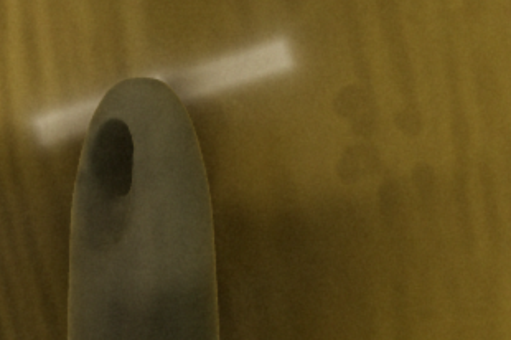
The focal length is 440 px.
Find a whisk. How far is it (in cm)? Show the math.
Pixel: (154, 314)
Endpoints: (67, 300), (217, 300)
Span in pixels = 217 − 67 = 150 px
Actual span ≈ 2.4 cm
Distance from the camera = focal length × actual span ÷ span in pixels = 440 × 2.4 ÷ 150 = 7.0 cm
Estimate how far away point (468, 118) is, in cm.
10.8
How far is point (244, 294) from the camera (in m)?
0.114
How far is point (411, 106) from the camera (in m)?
0.108
